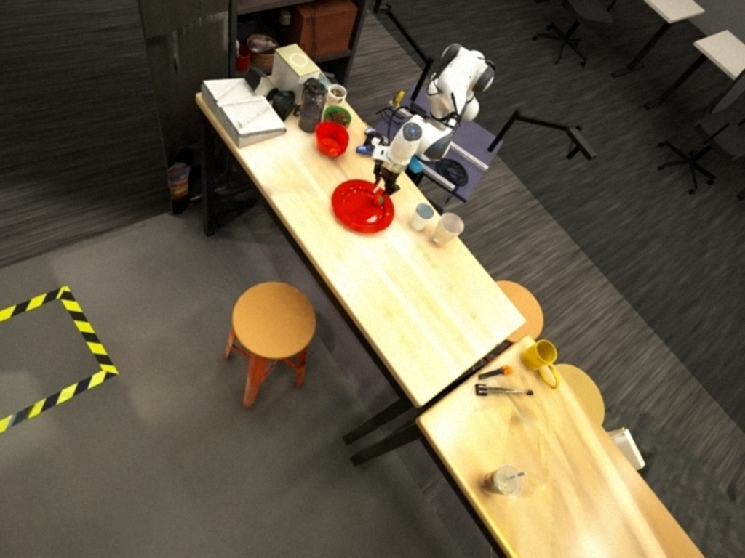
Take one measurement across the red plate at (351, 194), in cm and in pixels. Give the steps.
True span ≈ 25.9 cm
Edge pixels: (340, 183), (385, 228)
Apparent span = √((385 - 340)² + (228 - 183)²) = 64 px
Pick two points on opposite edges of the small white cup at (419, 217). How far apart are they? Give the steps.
True span ≈ 11.5 cm
Edge pixels: (411, 228), (429, 205)
Apparent span = √((429 - 411)² + (228 - 205)²) = 29 px
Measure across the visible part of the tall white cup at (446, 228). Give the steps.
True span ≈ 14.9 cm
Edge pixels: (432, 243), (459, 216)
Apparent span = √((459 - 432)² + (243 - 216)²) = 38 px
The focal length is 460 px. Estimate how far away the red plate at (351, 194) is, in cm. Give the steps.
Distance = focal length · true span / apparent span = 460 · 25.9 / 64 = 186.2 cm
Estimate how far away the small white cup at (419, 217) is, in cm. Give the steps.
Distance = focal length · true span / apparent span = 460 · 11.5 / 29 = 182.4 cm
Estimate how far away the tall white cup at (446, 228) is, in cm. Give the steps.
Distance = focal length · true span / apparent span = 460 · 14.9 / 38 = 180.4 cm
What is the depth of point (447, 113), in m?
2.192
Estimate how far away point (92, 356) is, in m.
2.239
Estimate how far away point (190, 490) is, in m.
2.091
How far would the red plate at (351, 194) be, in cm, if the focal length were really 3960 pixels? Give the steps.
Distance = focal length · true span / apparent span = 3960 · 25.9 / 64 = 1602.6 cm
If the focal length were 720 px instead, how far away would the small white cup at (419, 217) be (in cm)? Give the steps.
Distance = focal length · true span / apparent span = 720 · 11.5 / 29 = 285.5 cm
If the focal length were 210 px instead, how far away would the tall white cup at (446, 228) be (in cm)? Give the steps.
Distance = focal length · true span / apparent span = 210 · 14.9 / 38 = 82.3 cm
